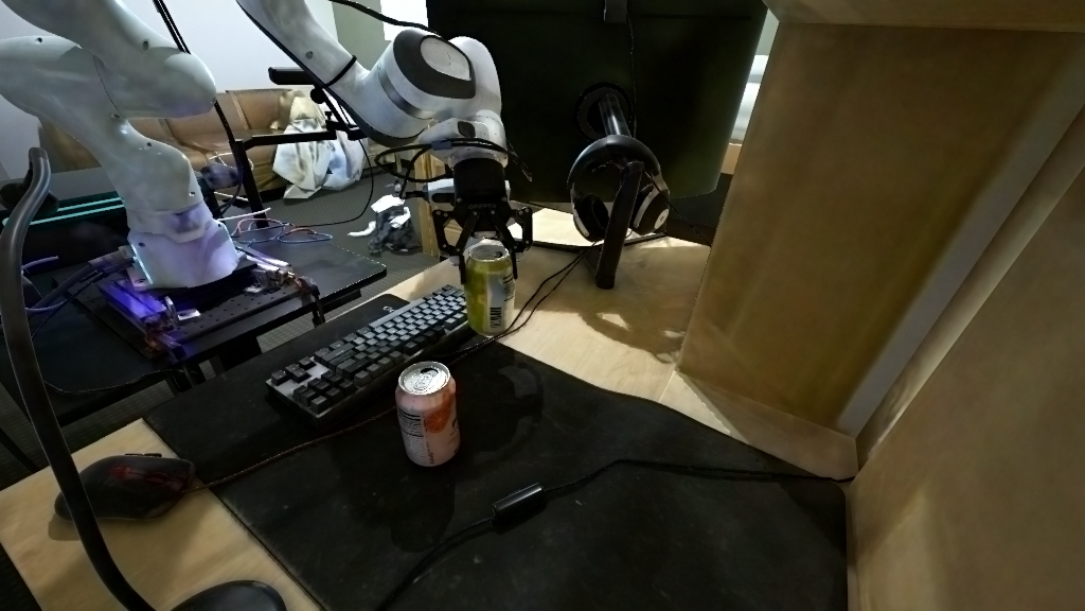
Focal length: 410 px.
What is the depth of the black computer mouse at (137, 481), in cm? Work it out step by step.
Physical size ≈ 7.1 cm
Edges: (137, 454), (137, 519)
Size in pixels = 519 − 454 = 65 px
Distance = focal length × physical size / size in pixels = 410 × 7.1 / 65 = 44.8 cm
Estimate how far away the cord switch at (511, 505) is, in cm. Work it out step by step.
Physical size ≈ 5.9 cm
Edges: (493, 514), (544, 489)
Size in pixels = √((544 − 493)² + (514 − 489)²) = 57 px
Distance = focal length × physical size / size in pixels = 410 × 5.9 / 57 = 42.4 cm
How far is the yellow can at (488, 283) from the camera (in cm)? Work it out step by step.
Physical size ≈ 13.0 cm
Edges: (488, 245), (488, 336)
Size in pixels = 336 − 245 = 91 px
Distance = focal length × physical size / size in pixels = 410 × 13.0 / 91 = 58.6 cm
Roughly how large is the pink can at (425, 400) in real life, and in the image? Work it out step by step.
Physical size ≈ 12.3 cm
Edges: (422, 361), (432, 466)
Size in pixels = √((432 − 422)² + (466 − 361)²) = 105 px
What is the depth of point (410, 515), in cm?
44.1
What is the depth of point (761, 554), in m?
0.407
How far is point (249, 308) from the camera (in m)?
0.796
